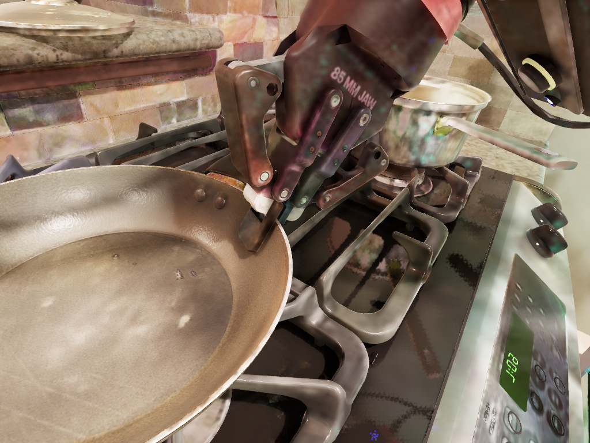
Between the stove knob at (537, 237) and point (544, 320), which is nearer the lens? Use a full sentence.

In the comparison between point (544, 320) and the stove knob at (537, 237), the closer to the camera is point (544, 320).

I need to know which is nearer the camera, the grate at (305, 314) or the saucepan at (421, 122). Use a full sentence.

The nearer to the camera, of the grate at (305, 314) and the saucepan at (421, 122), is the grate.

In this picture, how far from the camera is point (563, 146)? Report lengths in centimeters. Use a full sentence.

Relative to the camera, point (563, 146) sits at a depth of 77.1 cm.

Along the viewing direction, how far away is point (573, 44)? Report lengths in centimeters. Use a full sentence.

Relative to the camera, point (573, 44) sits at a depth of 11.8 cm.

Camera distance of point (335, 24)? Report lengths in centimeters. Tell me briefly.

The camera depth at point (335, 24) is 14.4 cm.

How far does the camera sit from point (140, 13)? Report lengths in centimeters. Tell me briefly.

Point (140, 13) appears at a camera distance of 65.5 cm.

When you look at this picture and think about how far things are from the camera, which would you say is nearer, point (412, 1) or point (434, 115)? Use a full sentence.

Comparing point (412, 1) and point (434, 115), the smaller distance from the camera belongs to point (412, 1).

